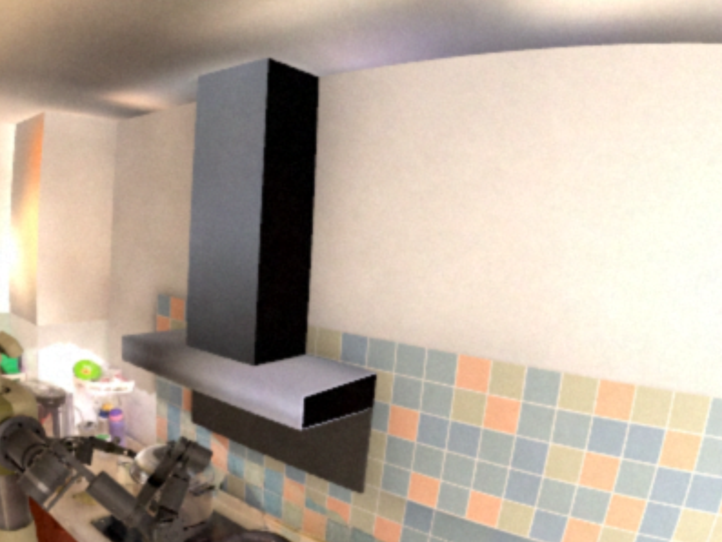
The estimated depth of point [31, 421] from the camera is 118 centimeters.
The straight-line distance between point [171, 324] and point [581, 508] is 167 centimeters.
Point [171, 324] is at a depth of 208 centimeters.
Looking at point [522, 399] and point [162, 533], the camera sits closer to point [162, 533].
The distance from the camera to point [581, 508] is 120 centimeters.
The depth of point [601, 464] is 118 centimeters.
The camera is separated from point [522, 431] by 130 centimeters.
